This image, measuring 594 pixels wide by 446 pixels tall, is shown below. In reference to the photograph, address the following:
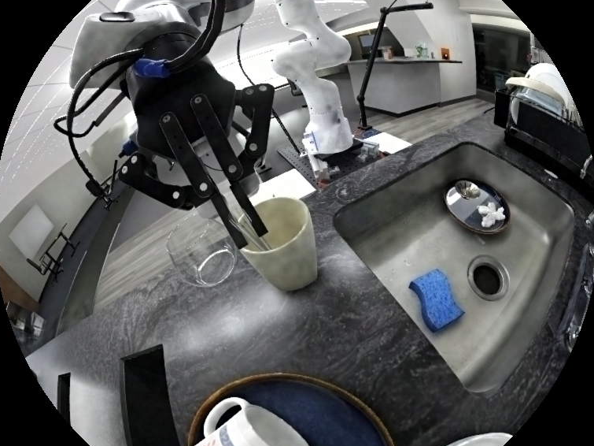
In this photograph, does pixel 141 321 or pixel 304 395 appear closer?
pixel 304 395

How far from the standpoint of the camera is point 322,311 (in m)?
0.26

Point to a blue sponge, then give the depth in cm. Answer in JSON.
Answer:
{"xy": [438, 296], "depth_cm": 31.6}

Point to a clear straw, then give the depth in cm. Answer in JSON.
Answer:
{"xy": [235, 213], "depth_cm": 11.5}

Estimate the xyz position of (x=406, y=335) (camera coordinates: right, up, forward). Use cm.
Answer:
(12.9, -13.2, 19.8)

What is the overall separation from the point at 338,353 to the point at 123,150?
1.149 ft

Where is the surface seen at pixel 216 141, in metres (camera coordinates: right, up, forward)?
(-0.050, 0.051, 0.117)

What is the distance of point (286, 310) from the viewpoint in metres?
0.27

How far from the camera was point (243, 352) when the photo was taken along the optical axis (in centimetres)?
23.7

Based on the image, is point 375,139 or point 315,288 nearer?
point 315,288

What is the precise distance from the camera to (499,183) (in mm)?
398

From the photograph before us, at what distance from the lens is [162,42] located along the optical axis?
0.292 ft

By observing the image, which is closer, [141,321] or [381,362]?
[381,362]

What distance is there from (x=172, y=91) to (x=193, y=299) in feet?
1.07

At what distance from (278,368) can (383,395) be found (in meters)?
0.13

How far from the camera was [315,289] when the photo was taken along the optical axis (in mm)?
282

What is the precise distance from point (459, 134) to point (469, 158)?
8.3 cm

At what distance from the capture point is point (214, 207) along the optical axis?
124mm

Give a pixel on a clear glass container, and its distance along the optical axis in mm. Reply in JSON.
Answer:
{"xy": [208, 243], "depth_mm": 286}

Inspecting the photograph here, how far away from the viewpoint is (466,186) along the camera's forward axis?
46.7 centimetres
